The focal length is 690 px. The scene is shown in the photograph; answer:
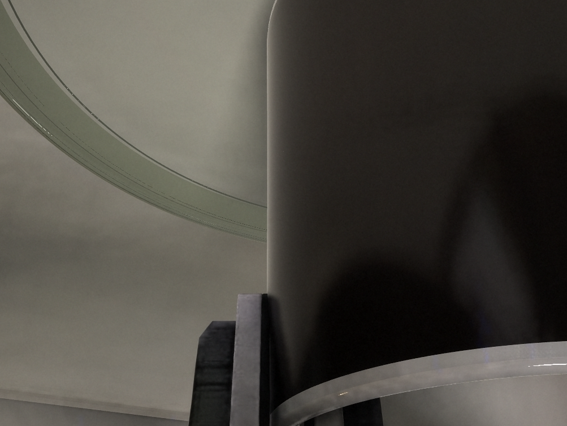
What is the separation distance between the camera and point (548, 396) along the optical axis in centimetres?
16.1

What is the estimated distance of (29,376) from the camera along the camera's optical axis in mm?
473

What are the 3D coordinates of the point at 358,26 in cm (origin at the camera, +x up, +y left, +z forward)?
(3.5, -1.4, 12.7)

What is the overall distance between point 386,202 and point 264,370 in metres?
0.036

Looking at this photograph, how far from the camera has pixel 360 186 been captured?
111 millimetres

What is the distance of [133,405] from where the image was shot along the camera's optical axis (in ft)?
1.735

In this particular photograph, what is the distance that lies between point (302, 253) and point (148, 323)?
0.294 meters

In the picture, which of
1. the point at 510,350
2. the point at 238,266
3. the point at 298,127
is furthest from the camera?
the point at 238,266

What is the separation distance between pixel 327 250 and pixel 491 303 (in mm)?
29

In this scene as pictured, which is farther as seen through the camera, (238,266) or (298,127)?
(238,266)

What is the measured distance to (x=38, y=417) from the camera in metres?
0.503

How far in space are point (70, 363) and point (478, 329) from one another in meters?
0.405

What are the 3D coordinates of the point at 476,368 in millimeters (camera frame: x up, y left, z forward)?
(-20, -25, 88)

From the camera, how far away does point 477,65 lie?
112mm

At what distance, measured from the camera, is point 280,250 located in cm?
12.6

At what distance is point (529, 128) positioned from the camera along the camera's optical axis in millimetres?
104

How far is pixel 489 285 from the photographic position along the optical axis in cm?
9.3

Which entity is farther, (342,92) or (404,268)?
(342,92)

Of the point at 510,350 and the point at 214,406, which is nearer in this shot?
the point at 510,350

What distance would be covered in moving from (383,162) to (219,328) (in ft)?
0.153

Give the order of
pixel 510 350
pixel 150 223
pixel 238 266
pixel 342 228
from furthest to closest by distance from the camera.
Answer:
1. pixel 238 266
2. pixel 150 223
3. pixel 342 228
4. pixel 510 350

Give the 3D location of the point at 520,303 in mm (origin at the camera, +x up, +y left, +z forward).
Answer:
(-12, -31, 91)
